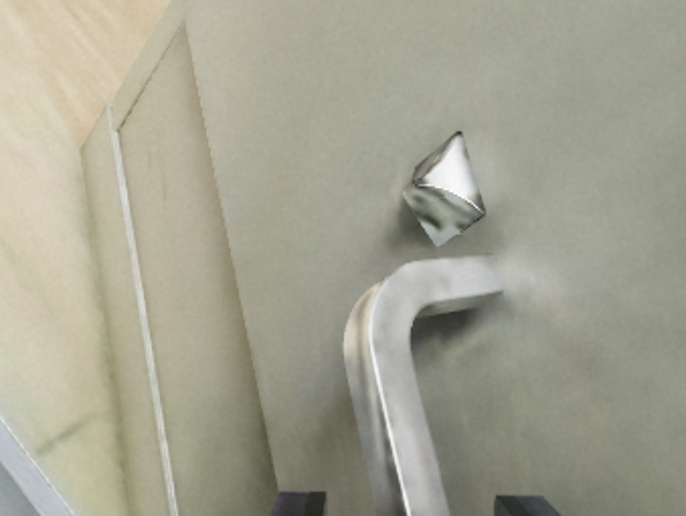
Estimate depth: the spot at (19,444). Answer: 0.335 metres
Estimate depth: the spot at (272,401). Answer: 0.235 metres
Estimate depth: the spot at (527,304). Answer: 0.159 metres
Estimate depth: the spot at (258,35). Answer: 0.239 metres
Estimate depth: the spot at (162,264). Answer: 0.319 metres
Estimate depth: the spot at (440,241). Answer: 0.176 metres
